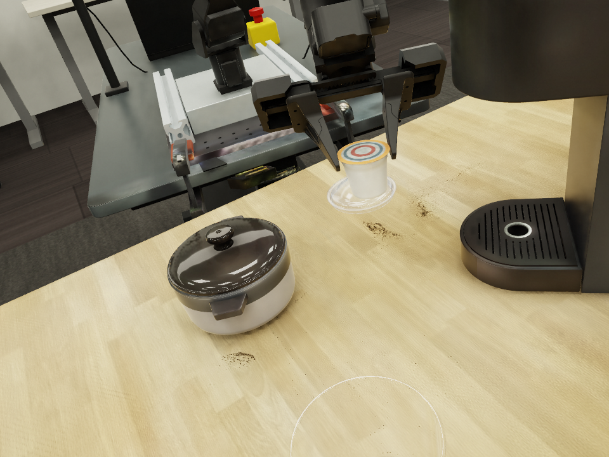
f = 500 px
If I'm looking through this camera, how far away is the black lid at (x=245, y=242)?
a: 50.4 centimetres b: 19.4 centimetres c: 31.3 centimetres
a: 50.4 centimetres
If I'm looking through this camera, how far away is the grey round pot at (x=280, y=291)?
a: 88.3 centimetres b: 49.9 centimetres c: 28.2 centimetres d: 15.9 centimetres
b: 49.9 centimetres
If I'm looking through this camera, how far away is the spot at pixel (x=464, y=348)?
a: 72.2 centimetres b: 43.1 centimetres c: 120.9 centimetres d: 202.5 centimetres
b: 43.1 centimetres
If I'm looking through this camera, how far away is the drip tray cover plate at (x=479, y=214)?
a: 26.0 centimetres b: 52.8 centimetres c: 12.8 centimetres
b: 52.8 centimetres
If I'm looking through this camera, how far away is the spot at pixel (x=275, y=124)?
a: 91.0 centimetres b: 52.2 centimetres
b: 52.2 centimetres
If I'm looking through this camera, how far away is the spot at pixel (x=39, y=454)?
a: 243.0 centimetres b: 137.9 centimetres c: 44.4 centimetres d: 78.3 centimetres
c: 44.4 centimetres
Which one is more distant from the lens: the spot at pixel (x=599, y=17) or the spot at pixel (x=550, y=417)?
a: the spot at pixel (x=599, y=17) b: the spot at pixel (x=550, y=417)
b: the spot at pixel (x=550, y=417)
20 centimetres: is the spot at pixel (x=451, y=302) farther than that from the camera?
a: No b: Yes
b: Yes
